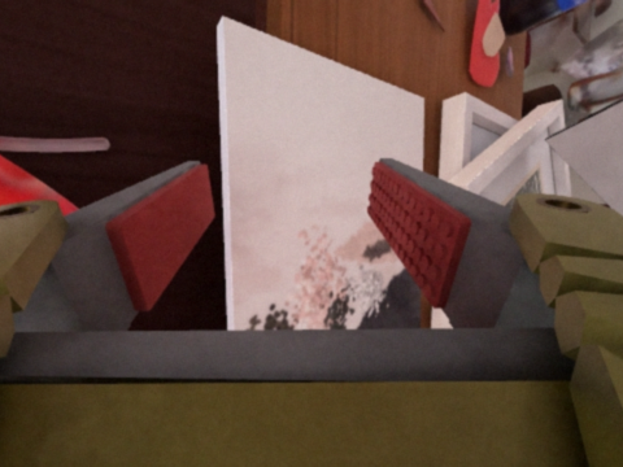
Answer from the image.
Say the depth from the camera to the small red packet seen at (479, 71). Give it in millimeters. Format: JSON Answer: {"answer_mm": 341}
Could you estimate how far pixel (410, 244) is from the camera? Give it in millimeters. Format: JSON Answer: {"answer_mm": 69}
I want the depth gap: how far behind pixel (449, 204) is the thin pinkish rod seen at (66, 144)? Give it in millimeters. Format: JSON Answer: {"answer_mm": 90}
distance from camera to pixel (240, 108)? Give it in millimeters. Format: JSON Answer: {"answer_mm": 154}
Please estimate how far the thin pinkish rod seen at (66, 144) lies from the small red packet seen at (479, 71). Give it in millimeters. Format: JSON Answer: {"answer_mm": 427}
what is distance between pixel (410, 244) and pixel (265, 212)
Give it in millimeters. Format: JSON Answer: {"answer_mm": 114}
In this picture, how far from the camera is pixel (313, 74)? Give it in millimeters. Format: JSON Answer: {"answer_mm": 186}
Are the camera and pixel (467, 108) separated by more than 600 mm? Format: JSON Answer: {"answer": false}
